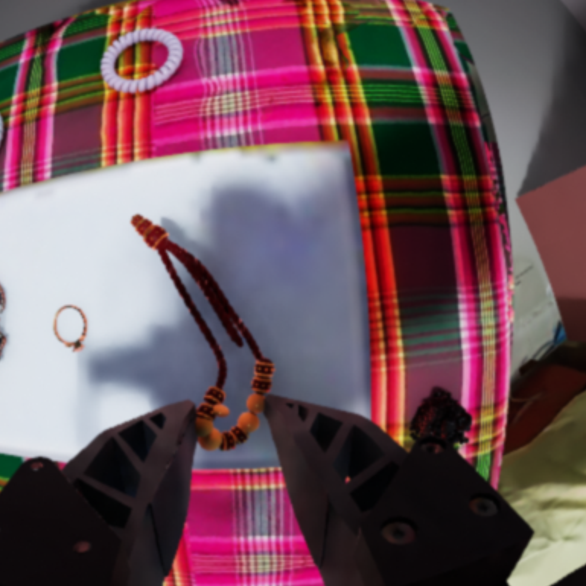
<question>From where this photo was taken, how far away is the spiral hair tie at (114,84), in centimetres? Number only.</question>
<answer>18.6</answer>
<question>Compare the dark beaded accessory at (455,420) with pixel (344,460): which one is closer to the camera?</question>
<answer>pixel (344,460)</answer>
<question>depth from camera for the red cord bracelet at (250,419)
In centimetres, please. Number only.</question>
<answer>11.7</answer>
<question>How far is it from the red cord bracelet at (250,419) over to pixel (181,293), in centimetres? Number only.</question>
<answer>4.8</answer>
<question>Say how far pixel (366,323) is from the dark beaded accessory at (455,420). In centimetres, please. Number only.</question>
<answer>7.3</answer>
<question>How far into the scene is pixel (181,293), counting from the camera, in centimetres? Number only.</question>
<answer>11.8</answer>
